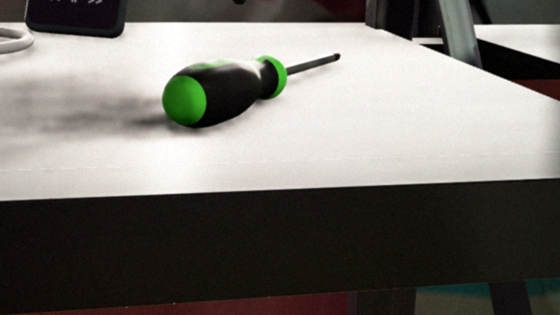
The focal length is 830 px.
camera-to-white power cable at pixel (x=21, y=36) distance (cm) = 52.2
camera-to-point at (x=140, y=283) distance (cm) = 28.5
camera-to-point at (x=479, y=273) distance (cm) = 31.8
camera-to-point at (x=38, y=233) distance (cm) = 27.0
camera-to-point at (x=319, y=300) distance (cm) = 77.4
